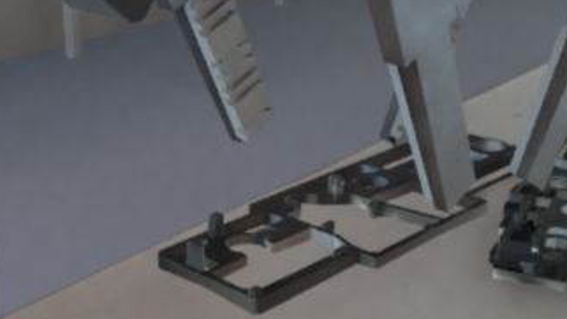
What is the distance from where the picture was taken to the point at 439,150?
23.1cm

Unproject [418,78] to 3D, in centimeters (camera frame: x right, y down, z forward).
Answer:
(2.8, -1.7, 21.7)

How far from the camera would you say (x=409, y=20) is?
20.8cm

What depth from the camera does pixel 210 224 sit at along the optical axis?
25.1 cm

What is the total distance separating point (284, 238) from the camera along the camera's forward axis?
25.1 centimetres

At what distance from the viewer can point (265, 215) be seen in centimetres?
26.6

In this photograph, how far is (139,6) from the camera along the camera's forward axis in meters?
0.193

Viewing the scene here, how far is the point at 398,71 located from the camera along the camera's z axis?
0.220 m

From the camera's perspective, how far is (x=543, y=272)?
34.0 centimetres

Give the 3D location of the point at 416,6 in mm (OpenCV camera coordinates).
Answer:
(26, -30, 208)

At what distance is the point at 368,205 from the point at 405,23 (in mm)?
71

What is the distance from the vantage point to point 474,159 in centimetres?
30.9

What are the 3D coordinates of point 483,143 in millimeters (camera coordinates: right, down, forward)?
(61, -5, 319)
